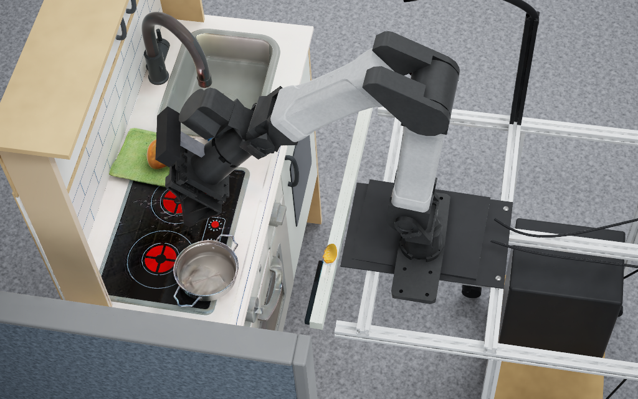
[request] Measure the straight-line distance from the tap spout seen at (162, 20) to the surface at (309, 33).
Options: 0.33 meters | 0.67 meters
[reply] 0.33 meters
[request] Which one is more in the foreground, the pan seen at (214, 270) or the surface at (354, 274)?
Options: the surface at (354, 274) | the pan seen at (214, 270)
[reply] the pan seen at (214, 270)
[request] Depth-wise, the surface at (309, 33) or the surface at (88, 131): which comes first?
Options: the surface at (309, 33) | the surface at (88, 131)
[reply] the surface at (88, 131)
